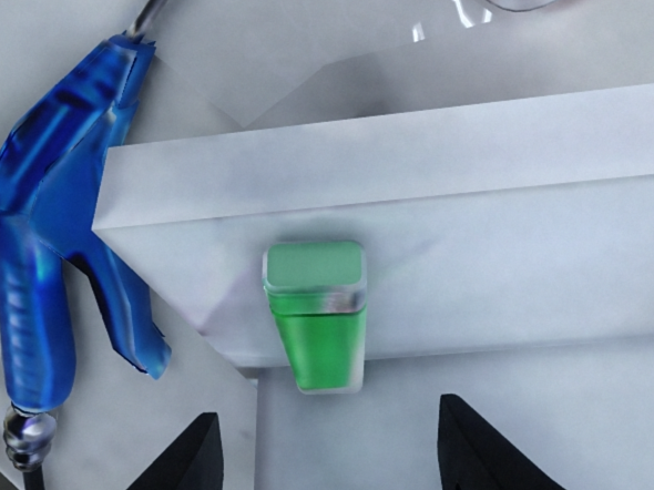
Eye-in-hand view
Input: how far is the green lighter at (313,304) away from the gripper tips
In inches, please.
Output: Roughly 0.9 inches.
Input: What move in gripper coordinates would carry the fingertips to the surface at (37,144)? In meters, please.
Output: Left: 0.105 meters, up: 0.015 meters, forward: 0.128 meters.
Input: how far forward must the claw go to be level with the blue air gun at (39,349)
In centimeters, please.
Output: Roughly 13.1 centimeters.
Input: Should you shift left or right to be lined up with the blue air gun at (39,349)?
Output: Left.
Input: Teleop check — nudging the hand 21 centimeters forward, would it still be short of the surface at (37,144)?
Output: Nope.
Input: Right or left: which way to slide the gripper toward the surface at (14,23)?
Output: Left.
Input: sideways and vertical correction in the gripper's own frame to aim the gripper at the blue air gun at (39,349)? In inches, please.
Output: Left: 4.8 inches, down: 3.1 inches.
